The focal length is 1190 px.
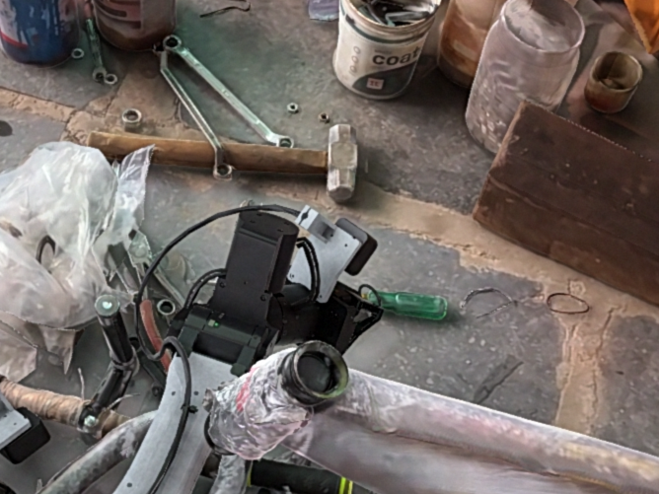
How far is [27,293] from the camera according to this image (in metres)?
1.187

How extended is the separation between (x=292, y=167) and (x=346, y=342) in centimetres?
31.4

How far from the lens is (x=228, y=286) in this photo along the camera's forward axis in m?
1.042

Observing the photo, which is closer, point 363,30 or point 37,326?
point 37,326

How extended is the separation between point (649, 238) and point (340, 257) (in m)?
0.371

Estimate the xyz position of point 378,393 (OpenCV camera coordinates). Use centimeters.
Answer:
(3.4, 10.3, 83.1)

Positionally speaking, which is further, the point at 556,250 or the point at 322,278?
the point at 556,250

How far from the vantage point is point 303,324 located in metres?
1.116

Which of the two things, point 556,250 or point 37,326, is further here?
point 556,250

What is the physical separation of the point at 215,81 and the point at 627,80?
51.1 centimetres

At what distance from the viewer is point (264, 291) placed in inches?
40.95

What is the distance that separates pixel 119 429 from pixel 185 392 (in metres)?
0.223

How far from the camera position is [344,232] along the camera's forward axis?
44.26 inches

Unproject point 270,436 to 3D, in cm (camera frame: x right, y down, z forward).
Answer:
(-4.1, 13.2, 82.8)

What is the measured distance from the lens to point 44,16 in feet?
4.559

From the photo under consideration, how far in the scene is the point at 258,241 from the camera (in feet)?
3.369

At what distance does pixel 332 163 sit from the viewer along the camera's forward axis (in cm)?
138.2
